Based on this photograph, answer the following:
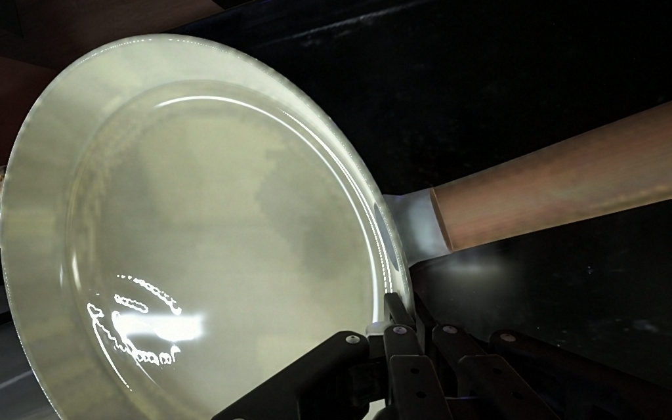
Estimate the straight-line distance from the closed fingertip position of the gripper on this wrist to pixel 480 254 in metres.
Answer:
0.069

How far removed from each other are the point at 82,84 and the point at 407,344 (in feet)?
0.753

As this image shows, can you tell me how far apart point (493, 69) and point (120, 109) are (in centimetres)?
23.9

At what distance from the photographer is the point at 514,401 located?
0.074m

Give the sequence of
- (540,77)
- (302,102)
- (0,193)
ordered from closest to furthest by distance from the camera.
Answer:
(302,102)
(540,77)
(0,193)

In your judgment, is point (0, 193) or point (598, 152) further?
point (0, 193)

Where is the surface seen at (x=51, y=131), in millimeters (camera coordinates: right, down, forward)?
(-188, -52, 207)

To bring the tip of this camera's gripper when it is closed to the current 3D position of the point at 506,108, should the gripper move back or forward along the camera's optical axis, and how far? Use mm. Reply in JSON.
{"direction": "forward", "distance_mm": 19}

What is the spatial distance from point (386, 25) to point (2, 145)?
1490mm

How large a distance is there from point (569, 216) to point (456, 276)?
0.095m

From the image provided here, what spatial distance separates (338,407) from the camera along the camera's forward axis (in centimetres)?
10.9

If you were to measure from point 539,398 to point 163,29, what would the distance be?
1650mm

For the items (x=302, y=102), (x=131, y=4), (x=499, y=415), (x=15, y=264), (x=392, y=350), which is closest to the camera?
(x=499, y=415)

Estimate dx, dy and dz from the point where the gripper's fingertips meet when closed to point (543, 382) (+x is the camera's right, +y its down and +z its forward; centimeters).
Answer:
(3.7, 0.6, -5.6)

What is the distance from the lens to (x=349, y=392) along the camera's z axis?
0.349 feet

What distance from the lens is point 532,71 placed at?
17.4cm

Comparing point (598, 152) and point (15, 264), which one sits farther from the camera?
point (15, 264)

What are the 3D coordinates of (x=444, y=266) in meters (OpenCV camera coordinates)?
(0.070, 0.037, 0.202)

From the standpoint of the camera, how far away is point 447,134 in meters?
0.191

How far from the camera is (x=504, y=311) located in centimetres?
19.4

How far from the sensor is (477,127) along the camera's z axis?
0.609 feet

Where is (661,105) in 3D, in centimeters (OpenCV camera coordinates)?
(11.2, -3.6, 10.8)

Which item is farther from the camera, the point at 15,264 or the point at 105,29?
the point at 105,29

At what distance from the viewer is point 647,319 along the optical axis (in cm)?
17.3

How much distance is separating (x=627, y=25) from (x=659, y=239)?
11.3 centimetres

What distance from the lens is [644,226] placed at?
0.168 metres

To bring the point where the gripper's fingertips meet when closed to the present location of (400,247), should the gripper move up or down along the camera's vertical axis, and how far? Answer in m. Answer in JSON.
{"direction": "up", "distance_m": 0.036}
